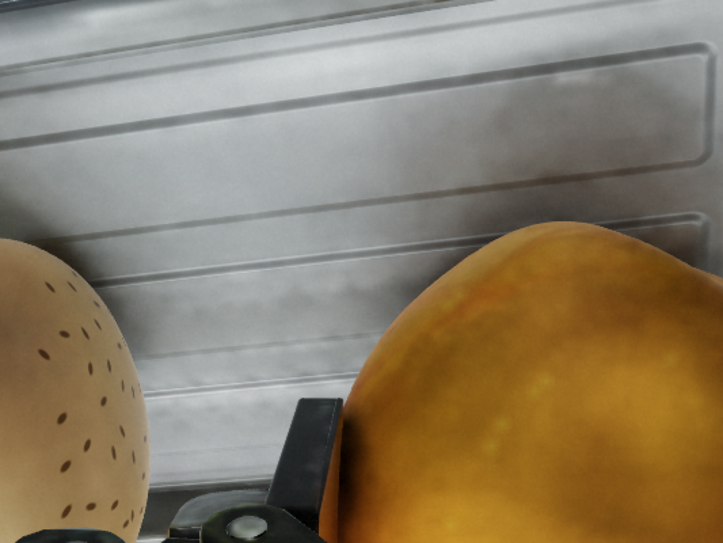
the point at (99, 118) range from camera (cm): 17
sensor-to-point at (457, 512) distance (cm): 13
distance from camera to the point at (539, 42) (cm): 15
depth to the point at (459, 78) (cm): 16
